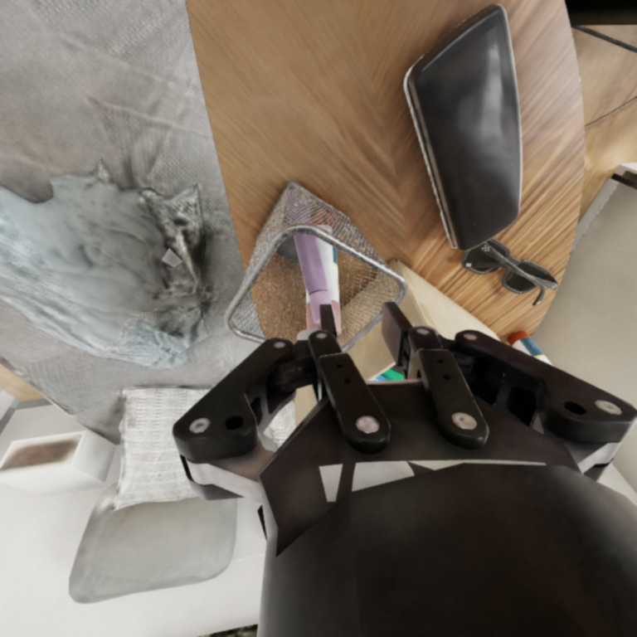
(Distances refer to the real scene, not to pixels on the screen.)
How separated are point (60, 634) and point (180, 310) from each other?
138.1 cm

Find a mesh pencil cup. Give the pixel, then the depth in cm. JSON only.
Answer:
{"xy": [274, 241], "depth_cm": 15.1}

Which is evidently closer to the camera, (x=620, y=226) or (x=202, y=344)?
(x=202, y=344)

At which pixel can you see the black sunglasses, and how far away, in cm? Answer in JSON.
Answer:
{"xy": [485, 255], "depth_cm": 31.1}

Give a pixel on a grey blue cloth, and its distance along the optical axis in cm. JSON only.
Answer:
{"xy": [133, 264], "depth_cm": 69.6}

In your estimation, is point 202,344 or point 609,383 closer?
point 202,344

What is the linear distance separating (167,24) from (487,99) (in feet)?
1.856

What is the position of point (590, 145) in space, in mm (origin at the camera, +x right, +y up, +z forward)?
(1140, 724, 1197)

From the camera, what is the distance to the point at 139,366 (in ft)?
3.377

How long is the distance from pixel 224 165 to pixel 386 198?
0.454ft

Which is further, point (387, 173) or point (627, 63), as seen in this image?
point (627, 63)

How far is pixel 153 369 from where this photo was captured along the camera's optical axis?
1053 mm

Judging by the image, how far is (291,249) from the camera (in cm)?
27.8

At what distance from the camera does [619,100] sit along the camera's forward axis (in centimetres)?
108.9

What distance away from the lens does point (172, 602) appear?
1.149 m

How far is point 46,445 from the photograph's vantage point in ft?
4.202

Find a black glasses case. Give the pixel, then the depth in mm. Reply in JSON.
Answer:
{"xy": [455, 108], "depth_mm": 179}

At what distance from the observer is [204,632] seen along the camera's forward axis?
109.2 centimetres

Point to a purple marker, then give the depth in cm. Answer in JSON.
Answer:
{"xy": [316, 280], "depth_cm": 20.8}

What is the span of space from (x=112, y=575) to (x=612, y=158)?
2612 millimetres

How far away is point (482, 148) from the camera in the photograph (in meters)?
0.198

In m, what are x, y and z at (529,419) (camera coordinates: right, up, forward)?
(0.078, -0.037, 0.106)
